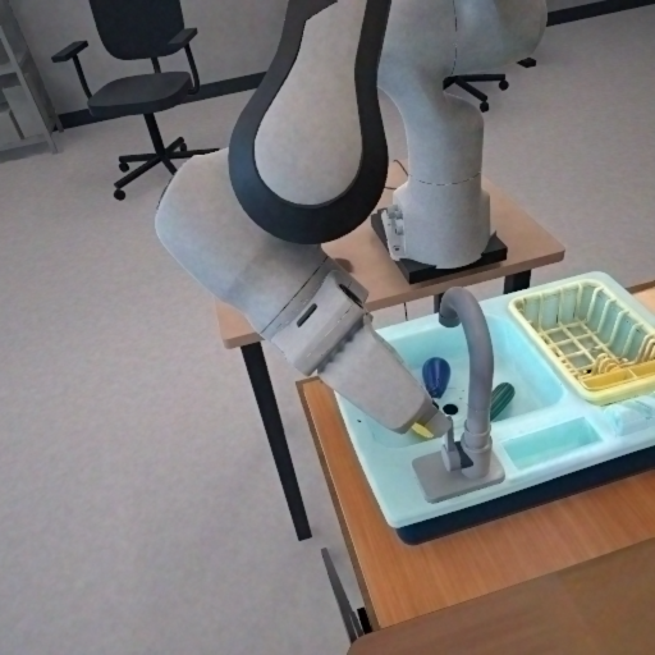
Q: What is the distance between the camera and the yellow dish rack near (583,385)? Use a full sentence.
A: The distance from the camera to the yellow dish rack near (583,385) comes out to 605 mm.
Q: Who's farther from the camera here, the spot at pixel (615,367) or the grey faucet spout near (475,329)? Use a full sentence.
A: Of the spot at pixel (615,367) and the grey faucet spout near (475,329), the more remote from the camera is the spot at pixel (615,367).
Q: What is the true 3D distance from the yellow dish rack near (583,385) to the spot at pixel (268,323)? Use a full sentence.
A: The actual distance between the yellow dish rack near (583,385) and the spot at pixel (268,323) is close to 360 mm.
